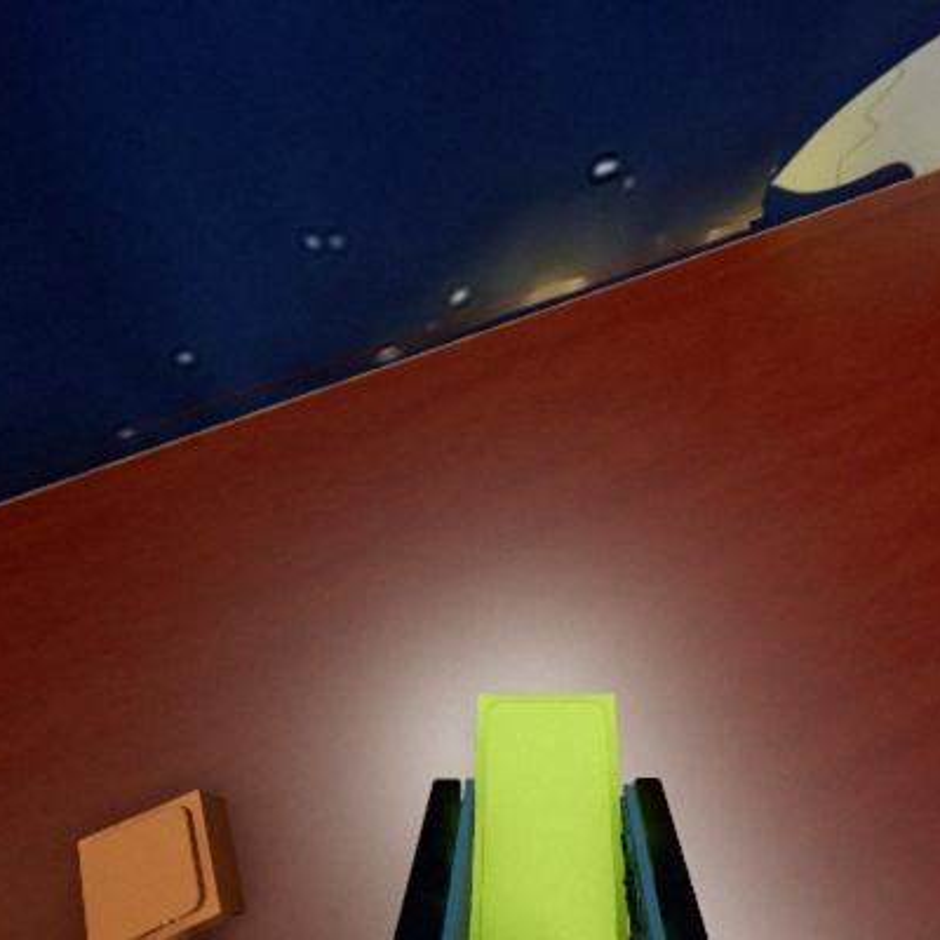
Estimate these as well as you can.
the brown brick at (170, 898) horizontal offset from tool tip:
0.094 metres left.
fingertips to the brown brick at (170, 898) along approach axis:
0.017 metres.
